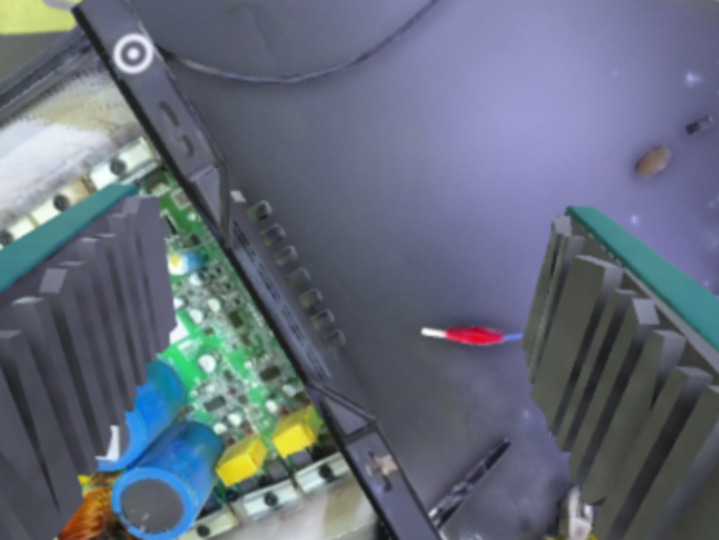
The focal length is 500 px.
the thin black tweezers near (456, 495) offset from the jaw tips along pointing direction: 9.3 cm.
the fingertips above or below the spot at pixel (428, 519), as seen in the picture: Above.
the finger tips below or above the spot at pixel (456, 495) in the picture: Above.
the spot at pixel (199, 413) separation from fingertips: 17.3 cm.
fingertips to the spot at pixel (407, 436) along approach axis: 10.7 cm.
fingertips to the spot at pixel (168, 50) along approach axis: 16.7 cm.
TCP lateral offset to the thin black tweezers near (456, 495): 5.2 cm to the right.
